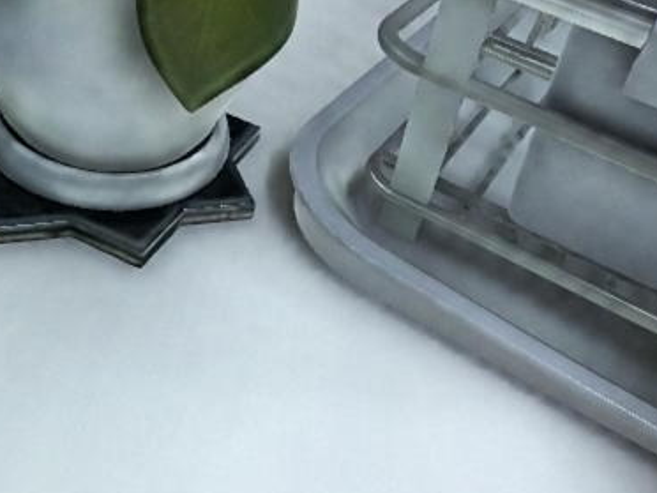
Please report how much more distance separates the camera from the star tile at (110, 235) than from the potted plant at (115, 71).
Options: 40mm | 21mm | 11mm | 6mm
Answer: 40mm
Distance between the spot at pixel (22, 166) and the star tile at (110, 235) please
Options: 79mm | 43mm | 23mm | 145mm
Answer: 43mm
What is the depth value of the dish rack at (460, 41)?
Options: 29mm | 265mm | 60mm | 126mm
Answer: 265mm
Say the depth of the spot at pixel (299, 138).
Options: 817mm | 532mm | 347mm
Answer: 347mm
From the camera, how far is the spot at pixel (113, 340)?
Options: 90mm | 157mm | 274mm
Answer: 274mm
How far off is the spot at pixel (165, 248) from whoever took this picture?
Options: 194mm | 313mm | 120mm
Answer: 313mm
Length of the straight line joining the spot at pixel (108, 0) and the dish rack at (460, 41)?
Options: 23mm | 110mm | 39mm | 65mm
Answer: 110mm
